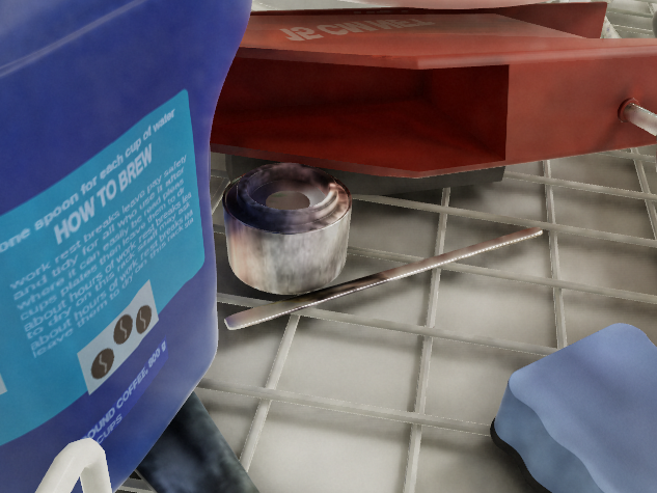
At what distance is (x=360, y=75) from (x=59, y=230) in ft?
0.668

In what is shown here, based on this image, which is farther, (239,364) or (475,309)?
(475,309)

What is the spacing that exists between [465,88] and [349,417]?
0.142 m

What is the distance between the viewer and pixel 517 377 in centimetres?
18.1

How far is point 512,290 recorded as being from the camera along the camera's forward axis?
0.250 metres

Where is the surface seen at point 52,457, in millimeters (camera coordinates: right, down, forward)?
(-54, 41, 140)

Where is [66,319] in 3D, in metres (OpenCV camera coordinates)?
(-0.047, 0.013, 0.128)

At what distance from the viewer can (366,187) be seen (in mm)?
278

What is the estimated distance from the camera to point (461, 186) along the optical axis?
0.302 m

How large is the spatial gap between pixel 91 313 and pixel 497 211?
196mm

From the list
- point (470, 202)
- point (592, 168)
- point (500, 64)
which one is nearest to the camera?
point (500, 64)

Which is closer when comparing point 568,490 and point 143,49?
point 143,49

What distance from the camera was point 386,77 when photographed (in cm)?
30.5

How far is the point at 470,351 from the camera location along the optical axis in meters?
0.225

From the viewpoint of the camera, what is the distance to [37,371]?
127 millimetres

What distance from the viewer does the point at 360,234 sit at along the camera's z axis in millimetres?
271

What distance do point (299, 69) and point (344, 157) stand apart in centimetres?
5.9
